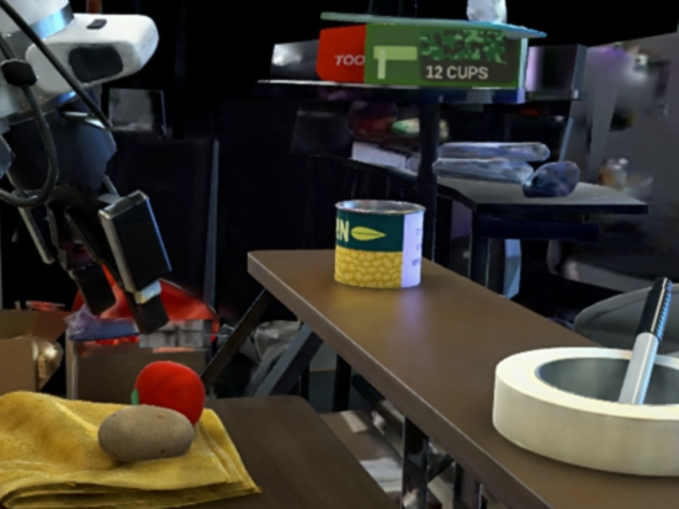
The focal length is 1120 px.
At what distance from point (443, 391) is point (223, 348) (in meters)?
0.427

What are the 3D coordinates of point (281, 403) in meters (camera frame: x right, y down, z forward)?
(-0.049, 0.127, 0.951)

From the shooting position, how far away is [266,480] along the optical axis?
778 millimetres

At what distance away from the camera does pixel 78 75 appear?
0.689 meters

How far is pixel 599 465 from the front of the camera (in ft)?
1.484

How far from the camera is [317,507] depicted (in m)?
0.733

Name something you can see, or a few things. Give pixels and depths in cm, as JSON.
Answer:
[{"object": "yellow towel", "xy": [52, 434], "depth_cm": 78.0}, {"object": "marker", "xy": [642, 366], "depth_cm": 51.2}, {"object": "beige potato", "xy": [118, 439], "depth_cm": 73.5}]

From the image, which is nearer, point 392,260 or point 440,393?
point 440,393

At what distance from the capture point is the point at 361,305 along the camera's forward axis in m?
0.750

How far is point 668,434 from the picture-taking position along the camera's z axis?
446 millimetres

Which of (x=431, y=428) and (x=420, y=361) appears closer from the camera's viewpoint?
(x=431, y=428)

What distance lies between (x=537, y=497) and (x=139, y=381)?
45.4 centimetres

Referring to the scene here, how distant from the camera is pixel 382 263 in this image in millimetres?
801

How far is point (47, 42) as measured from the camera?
0.680 metres

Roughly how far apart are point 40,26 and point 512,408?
386 mm

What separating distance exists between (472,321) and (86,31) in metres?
0.303

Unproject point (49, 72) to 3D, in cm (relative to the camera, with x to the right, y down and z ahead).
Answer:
(-17.7, -11.2, 68.6)

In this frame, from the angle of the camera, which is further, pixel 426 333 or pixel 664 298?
pixel 426 333
